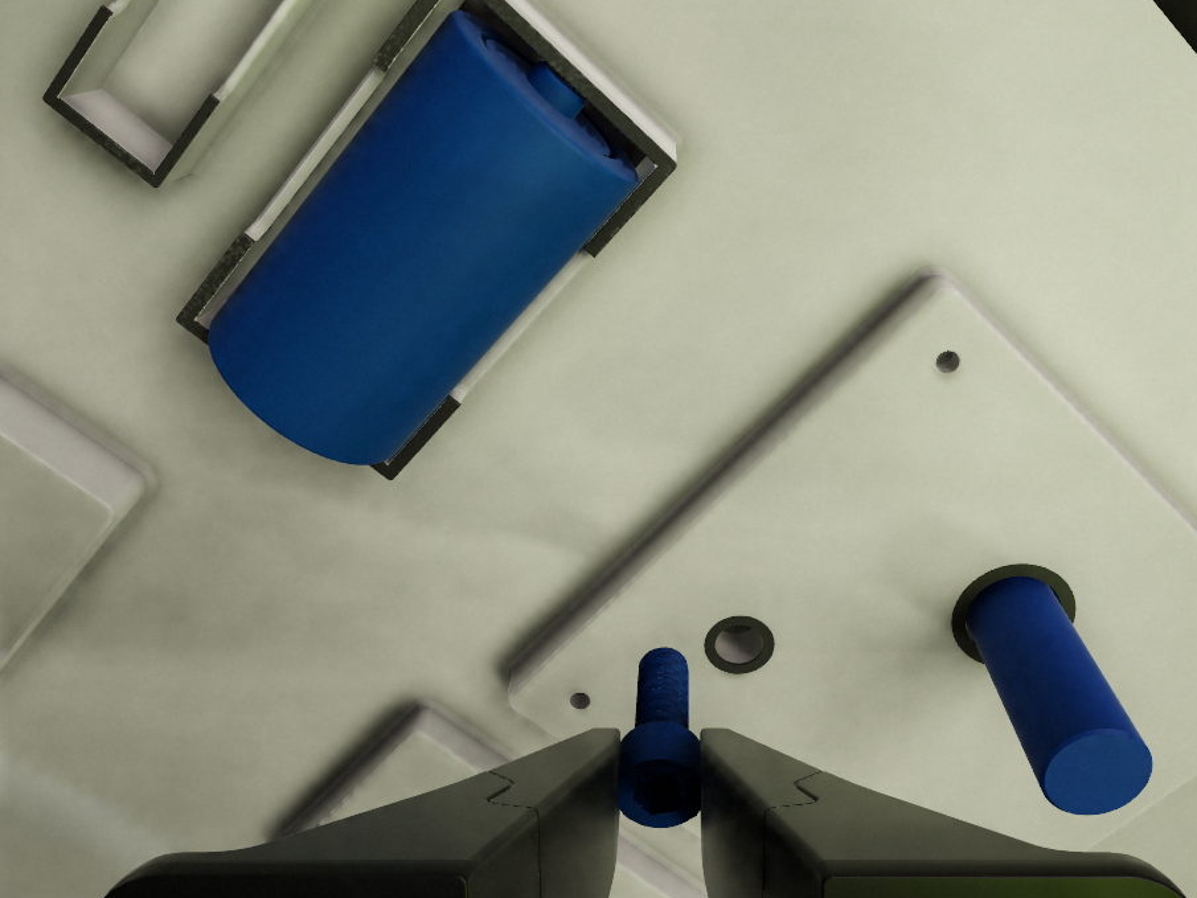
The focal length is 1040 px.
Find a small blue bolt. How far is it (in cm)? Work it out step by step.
Location: (656, 794)
Endpoints: (624, 737), (697, 737)
Size in the image = 697 - 624 = 73 px
Actual size ~ 1.0 cm
Distance from the camera = focal length * actual size / size in the image = 1040 * 1.0 / 73 = 14.2 cm
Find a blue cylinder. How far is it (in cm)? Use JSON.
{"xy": [1044, 692], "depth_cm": 15.7}
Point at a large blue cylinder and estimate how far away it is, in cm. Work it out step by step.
Location: (525, 163)
Endpoints: (321, 177), (511, 325)
Size in the image = sqrt((511 - 321)**2 + (325 - 177)**2) = 241 px
Actual size ~ 3.2 cm
Distance from the camera = focal length * actual size / size in the image = 1040 * 3.2 / 241 = 13.8 cm
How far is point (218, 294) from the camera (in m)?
0.153
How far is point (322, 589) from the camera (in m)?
0.194
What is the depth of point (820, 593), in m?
0.184
